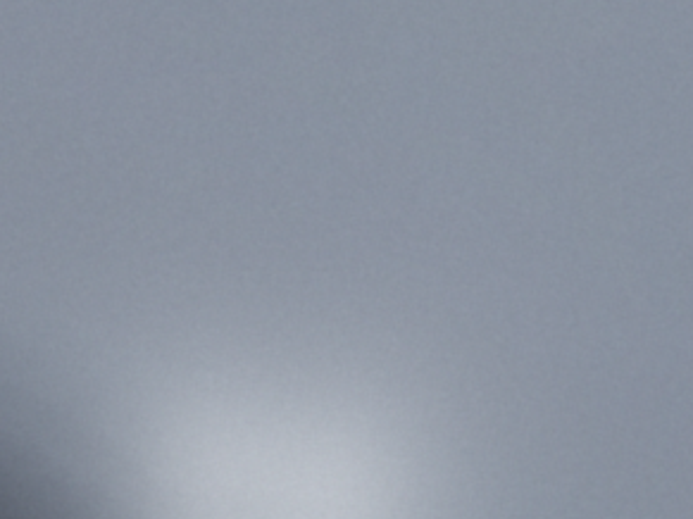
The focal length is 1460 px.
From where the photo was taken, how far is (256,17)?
0.366 feet

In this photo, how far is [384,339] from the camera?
104 mm

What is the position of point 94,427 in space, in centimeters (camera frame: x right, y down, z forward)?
(-1.7, 1.2, 10.1)

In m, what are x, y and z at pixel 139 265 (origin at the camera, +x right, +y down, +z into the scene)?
(-0.015, 0.000, 0.105)

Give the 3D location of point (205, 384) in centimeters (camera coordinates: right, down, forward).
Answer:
(-1.0, 0.9, 10.2)

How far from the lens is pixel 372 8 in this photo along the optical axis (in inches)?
4.40

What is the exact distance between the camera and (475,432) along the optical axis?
0.333ft

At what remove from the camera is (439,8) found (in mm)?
112

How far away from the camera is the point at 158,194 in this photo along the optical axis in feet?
0.351

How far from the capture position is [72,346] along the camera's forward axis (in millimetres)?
103

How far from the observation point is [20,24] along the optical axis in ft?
0.365

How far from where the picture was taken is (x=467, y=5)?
0.367 ft
